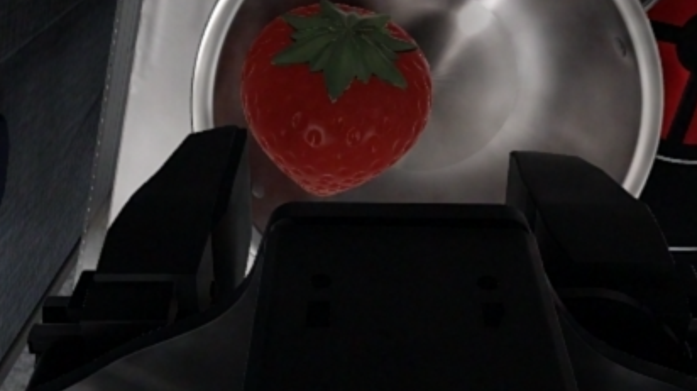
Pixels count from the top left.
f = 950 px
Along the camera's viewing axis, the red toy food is 188 mm out.
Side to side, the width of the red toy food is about 39 mm.
